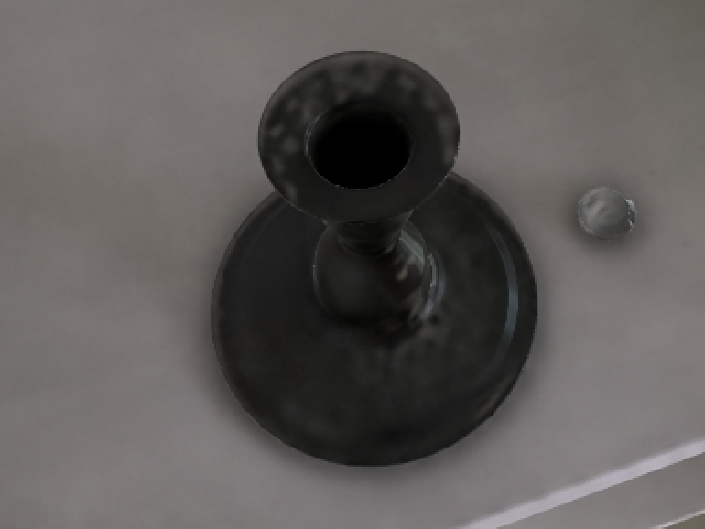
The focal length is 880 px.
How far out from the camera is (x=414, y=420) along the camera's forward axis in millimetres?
240

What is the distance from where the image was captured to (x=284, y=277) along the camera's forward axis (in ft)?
0.840

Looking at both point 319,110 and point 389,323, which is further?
point 389,323

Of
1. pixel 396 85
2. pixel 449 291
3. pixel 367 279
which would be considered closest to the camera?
pixel 396 85

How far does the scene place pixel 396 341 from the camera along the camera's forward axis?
0.796ft

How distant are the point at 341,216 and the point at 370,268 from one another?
0.049 metres

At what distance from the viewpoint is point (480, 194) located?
0.271 metres

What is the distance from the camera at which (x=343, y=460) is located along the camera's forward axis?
0.788ft

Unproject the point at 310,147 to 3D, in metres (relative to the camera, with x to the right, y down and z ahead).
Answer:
(-0.009, -0.025, 0.189)

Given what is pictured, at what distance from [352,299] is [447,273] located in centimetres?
3.6

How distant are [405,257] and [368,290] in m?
0.013

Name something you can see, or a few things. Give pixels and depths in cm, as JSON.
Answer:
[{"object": "glass pebble", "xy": [607, 213], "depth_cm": 26.2}, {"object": "candlestick", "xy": [378, 233], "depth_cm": 19.8}]

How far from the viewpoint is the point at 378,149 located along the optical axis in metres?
0.206

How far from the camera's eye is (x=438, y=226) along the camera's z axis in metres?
0.260

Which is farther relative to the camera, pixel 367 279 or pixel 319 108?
pixel 367 279

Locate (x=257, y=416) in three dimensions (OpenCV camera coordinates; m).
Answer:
(-0.026, 0.042, 0.247)

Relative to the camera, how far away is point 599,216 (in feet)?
0.858

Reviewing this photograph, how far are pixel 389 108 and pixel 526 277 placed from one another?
8.9 centimetres
